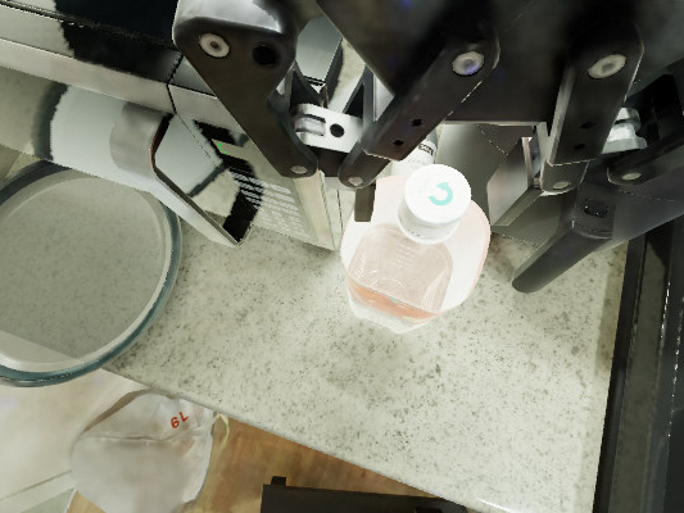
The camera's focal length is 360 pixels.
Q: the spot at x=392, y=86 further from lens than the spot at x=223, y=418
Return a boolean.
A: False
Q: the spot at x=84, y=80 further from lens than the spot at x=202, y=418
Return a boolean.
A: False
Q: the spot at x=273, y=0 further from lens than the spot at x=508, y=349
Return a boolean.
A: False
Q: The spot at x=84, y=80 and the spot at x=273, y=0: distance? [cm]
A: ~23 cm.
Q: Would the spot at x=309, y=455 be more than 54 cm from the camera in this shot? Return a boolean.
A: True
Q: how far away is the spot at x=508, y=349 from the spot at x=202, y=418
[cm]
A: ~98 cm.
